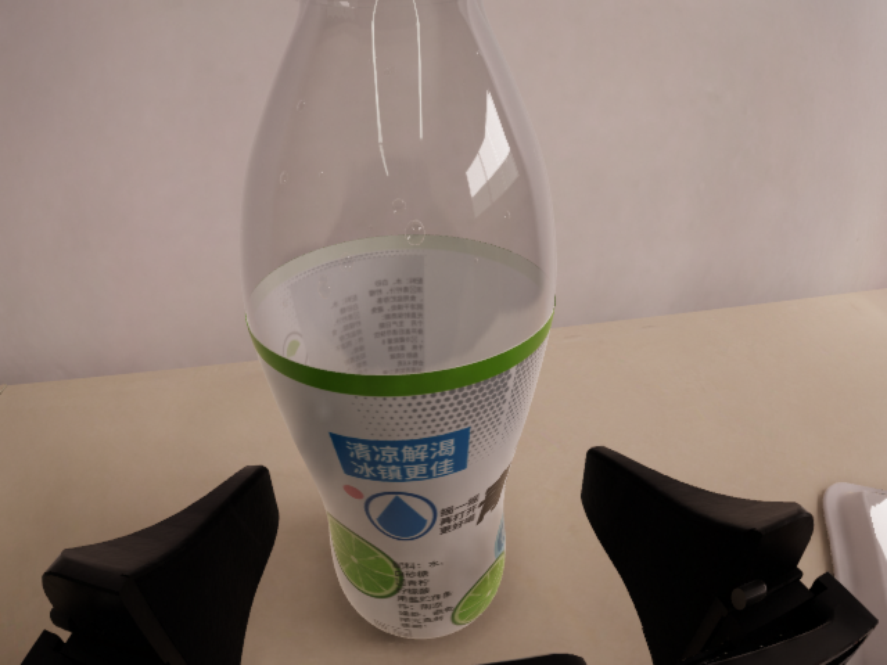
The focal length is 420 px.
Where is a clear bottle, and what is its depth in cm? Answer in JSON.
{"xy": [404, 184], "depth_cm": 5.4}
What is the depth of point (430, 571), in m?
0.11
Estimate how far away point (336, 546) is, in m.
0.12
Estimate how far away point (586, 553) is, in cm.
17.0
